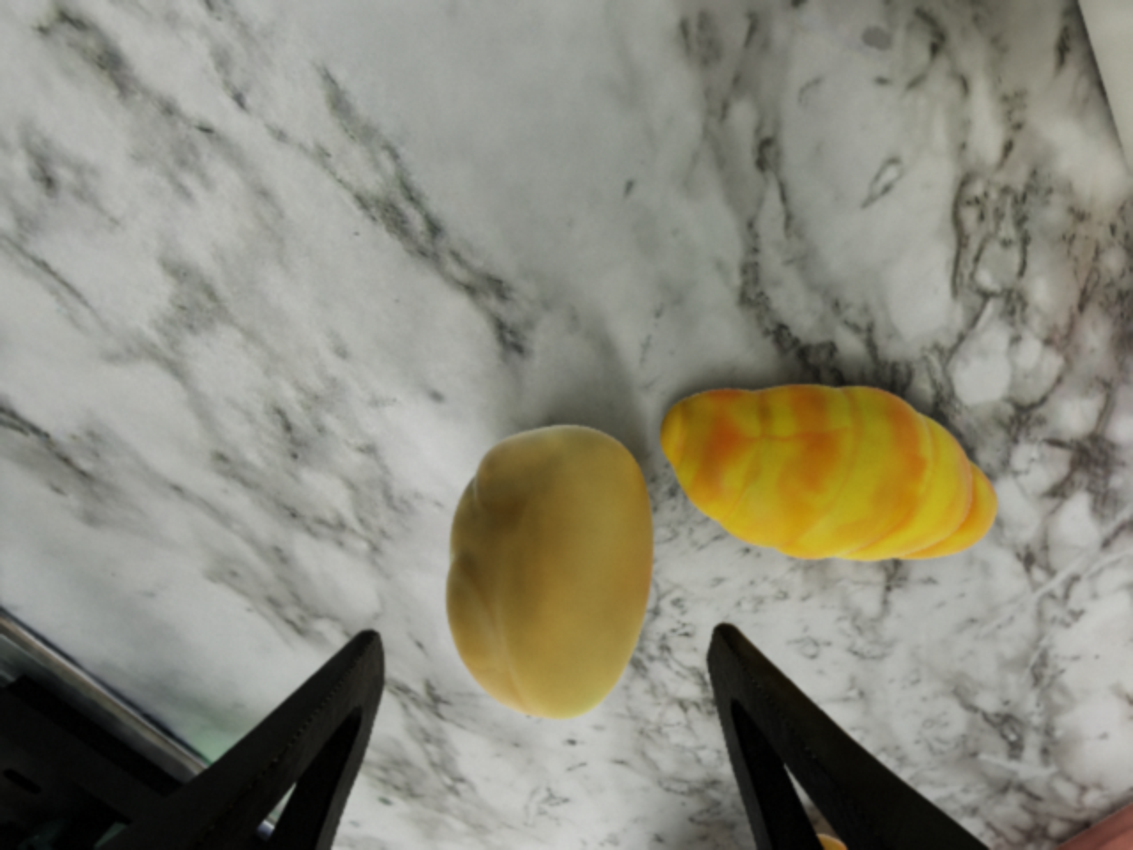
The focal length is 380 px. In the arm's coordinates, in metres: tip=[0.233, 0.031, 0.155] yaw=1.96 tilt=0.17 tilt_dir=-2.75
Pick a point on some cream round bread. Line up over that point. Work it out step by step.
Cream round bread: pixel (544, 509)
Spot straight below the gripper: (550, 524)
Error right in the picture ≈ -0.001 m
Error up in the picture ≈ 0.035 m
Picture right, in the arm's axes = (cos(yaw), sin(yaw)) = (cos(1.96), sin(1.96)) = (-0.379, 0.925)
Picture up, in the arm's axes = (-sin(yaw), cos(yaw)) = (-0.925, -0.379)
Move = error right × picture right + error up × picture up = -0.001 × (-0.379, 0.925) + 0.035 × (-0.925, -0.379) = (-0.032, -0.014) m
Target = tip + move = (0.233, 0.031) + (-0.032, -0.014) = (0.201, 0.017) m
Distance to move = √((-0.032)² + (-0.014)²) = 0.035 m
Lined up already (within 0.02 m)? 0.035 ≥ 0.02, so no
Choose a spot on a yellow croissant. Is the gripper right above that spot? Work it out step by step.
Yellow croissant: pixel (857, 503)
Spot straight below the gripper: (550, 524)
Error right in the picture ≈ 0.097 m
Error up in the picture ≈ 0.022 m
Picture right, in the arm's axes = (cos(yaw), sin(yaw)) = (cos(1.96), sin(1.96)) = (-0.379, 0.925)
Picture up, in the arm's axes = (-sin(yaw), cos(yaw)) = (-0.925, -0.379)
Move = error right × picture right + error up × picture up = 0.097 × (-0.379, 0.925) + 0.022 × (-0.925, -0.379) = (-0.057, 0.081) m
Target = tip + move = (0.233, 0.031) + (-0.057, 0.081) = (0.176, 0.112) m
Distance to move = √((-0.057)² + 0.081²) = 0.099 m
Lined up (within 0.02 m)? 0.099 ≥ 0.02, so no
